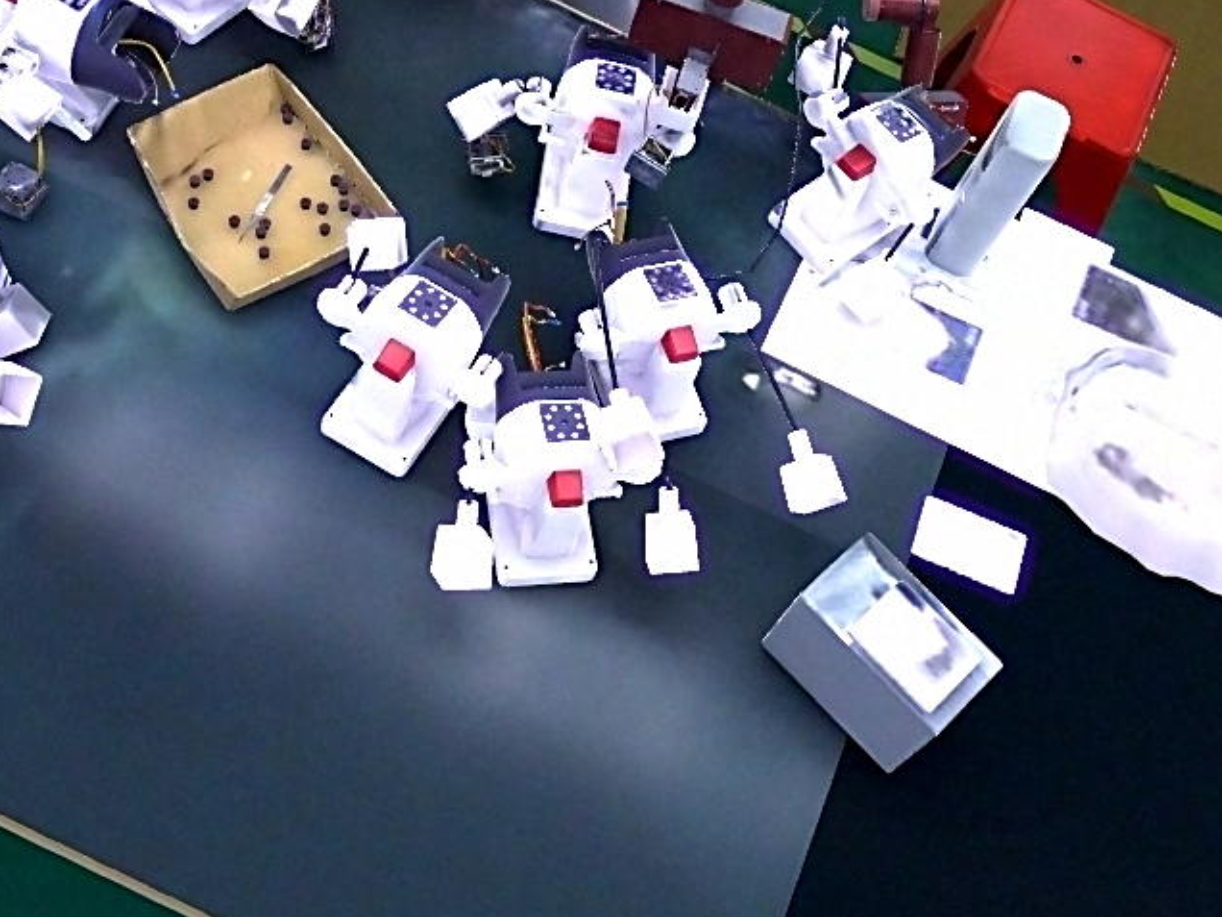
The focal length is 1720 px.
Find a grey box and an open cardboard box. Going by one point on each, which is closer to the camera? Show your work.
Grey box: at (857, 604), depth: about 175.6 cm
Open cardboard box: at (237, 156), depth: about 203.1 cm
Comparison: 175.6 < 203.1
Closer: grey box
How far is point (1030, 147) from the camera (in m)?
1.96
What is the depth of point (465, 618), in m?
1.82
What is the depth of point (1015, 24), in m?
2.81
